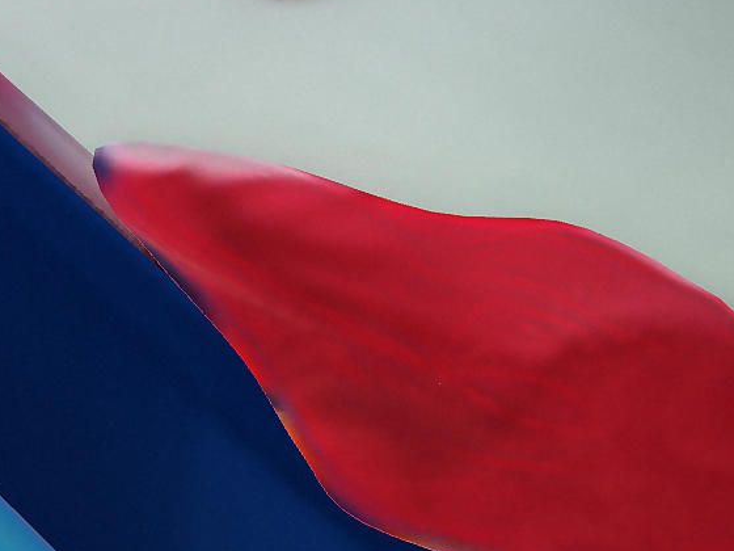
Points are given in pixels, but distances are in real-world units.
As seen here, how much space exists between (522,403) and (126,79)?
0.18 meters

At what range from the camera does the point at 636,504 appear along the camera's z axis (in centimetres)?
108.0

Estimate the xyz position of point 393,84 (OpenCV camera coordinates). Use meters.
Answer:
(0.008, -0.057, 1.219)

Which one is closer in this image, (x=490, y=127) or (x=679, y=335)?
(x=679, y=335)

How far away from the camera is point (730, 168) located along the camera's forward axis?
1.19 meters

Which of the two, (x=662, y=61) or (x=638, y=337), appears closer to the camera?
(x=638, y=337)

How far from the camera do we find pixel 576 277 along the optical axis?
1.15 meters

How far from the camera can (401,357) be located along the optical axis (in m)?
1.12

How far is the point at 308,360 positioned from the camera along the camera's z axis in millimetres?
1119

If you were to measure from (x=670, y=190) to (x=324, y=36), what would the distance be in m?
0.12

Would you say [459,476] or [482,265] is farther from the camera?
[482,265]

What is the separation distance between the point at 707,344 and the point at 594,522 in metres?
0.08

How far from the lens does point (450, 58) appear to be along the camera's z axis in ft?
4.04

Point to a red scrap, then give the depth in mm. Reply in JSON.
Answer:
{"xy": [412, 374], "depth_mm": 1117}

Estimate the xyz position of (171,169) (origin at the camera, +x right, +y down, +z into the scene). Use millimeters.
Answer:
(-57, -30, 1180)

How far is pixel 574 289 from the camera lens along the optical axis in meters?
1.15

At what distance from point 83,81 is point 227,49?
46 millimetres

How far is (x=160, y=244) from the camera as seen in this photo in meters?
1.15
